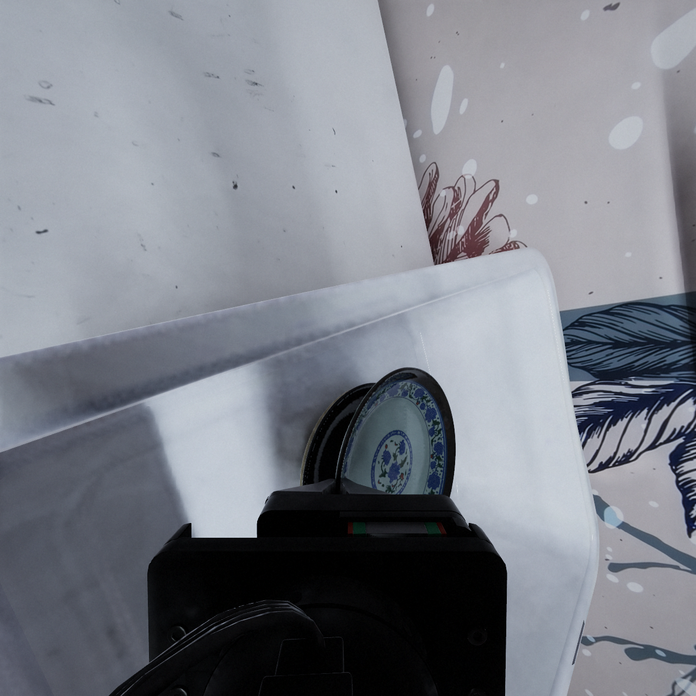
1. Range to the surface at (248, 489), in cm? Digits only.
22.4
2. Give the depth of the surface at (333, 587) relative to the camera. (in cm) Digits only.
7.9
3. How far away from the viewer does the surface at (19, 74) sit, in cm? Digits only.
16.6
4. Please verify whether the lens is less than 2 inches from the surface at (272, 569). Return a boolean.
False
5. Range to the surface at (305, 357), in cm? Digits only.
26.5
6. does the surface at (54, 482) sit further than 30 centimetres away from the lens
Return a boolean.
False
